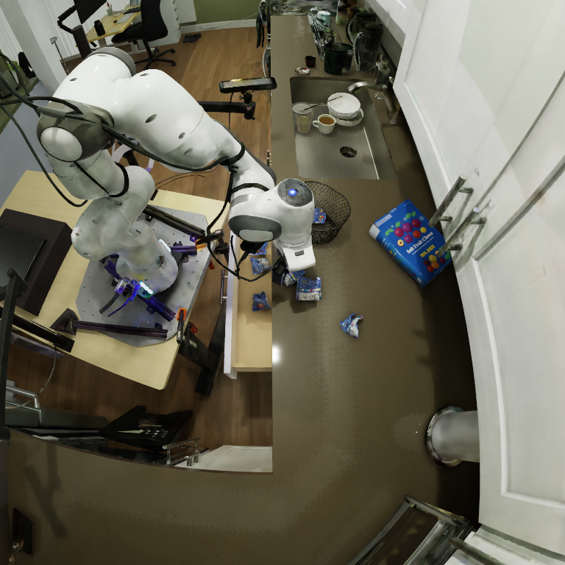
Give me the range from the camera to the surface at (460, 230). Measure in centimetres. 39.5
What is the distance between the blue snack box at (402, 226) and the surface at (274, 258), measured point to point in centimetres? 42.0
The blue snack box at (402, 226) is how far from the camera in centimetres? 96.0
Find the real distance, not the image one, between the surface at (101, 240) and the surface at (460, 230). Measure in centimetres. 66.8
Estimate how far the surface at (288, 354) lies from the surface at (486, 332) in the physical scene. Measure in centimetres. 56.3
